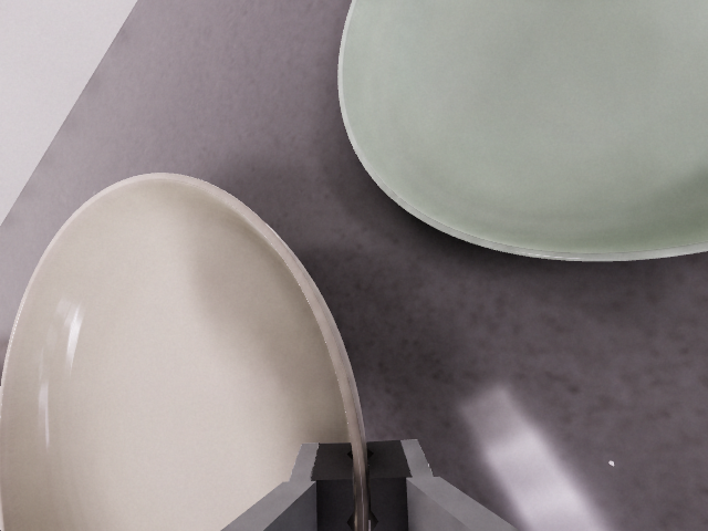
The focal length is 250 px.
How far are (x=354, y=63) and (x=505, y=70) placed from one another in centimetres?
7.4

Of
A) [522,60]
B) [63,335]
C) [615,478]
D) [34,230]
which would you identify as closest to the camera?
[615,478]

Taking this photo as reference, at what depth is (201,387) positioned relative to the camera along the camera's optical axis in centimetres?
11.3

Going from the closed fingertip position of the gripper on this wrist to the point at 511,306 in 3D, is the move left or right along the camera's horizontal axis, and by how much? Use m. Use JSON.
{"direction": "right", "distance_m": 0.069}

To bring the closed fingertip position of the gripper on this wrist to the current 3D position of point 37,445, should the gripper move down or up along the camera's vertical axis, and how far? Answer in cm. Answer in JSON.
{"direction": "down", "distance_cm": 3.6}

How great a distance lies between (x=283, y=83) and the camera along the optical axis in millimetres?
183

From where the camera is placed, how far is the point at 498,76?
0.121 metres

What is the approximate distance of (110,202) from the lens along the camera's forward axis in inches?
4.52

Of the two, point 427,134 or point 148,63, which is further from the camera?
point 148,63

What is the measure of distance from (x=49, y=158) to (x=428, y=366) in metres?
0.551

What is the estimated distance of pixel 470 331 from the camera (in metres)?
0.120

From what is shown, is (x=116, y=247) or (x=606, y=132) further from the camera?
(x=116, y=247)

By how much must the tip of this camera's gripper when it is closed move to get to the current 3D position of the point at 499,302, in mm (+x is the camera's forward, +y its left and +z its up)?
(42, -65, 41)

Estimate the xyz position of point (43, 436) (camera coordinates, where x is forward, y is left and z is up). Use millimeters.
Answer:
(136, 166, -91)

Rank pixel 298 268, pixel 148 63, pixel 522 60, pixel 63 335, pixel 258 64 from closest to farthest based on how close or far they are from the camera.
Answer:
pixel 298 268 → pixel 522 60 → pixel 63 335 → pixel 258 64 → pixel 148 63

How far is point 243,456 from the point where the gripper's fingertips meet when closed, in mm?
56

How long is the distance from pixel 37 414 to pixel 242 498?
0.132 meters

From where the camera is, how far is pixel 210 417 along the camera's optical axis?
0.110 m

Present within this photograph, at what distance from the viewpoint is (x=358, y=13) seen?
0.432 feet

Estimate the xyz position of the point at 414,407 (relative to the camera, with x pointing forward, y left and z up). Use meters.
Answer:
(0.128, -0.030, -0.071)

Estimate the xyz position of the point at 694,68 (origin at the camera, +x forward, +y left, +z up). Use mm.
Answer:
(94, -126, 73)

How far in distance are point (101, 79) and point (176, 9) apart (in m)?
0.144

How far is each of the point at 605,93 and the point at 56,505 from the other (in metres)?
0.318

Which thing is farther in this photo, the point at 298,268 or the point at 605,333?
the point at 605,333

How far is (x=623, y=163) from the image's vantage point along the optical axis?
10.0 cm

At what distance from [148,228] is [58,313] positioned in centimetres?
7.5

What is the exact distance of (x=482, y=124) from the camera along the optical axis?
0.400ft
